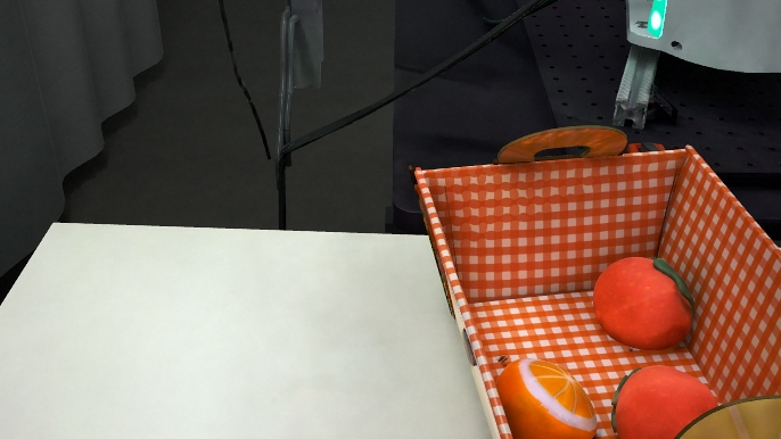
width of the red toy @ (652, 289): 0.059 metres
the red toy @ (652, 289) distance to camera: 0.566 metres
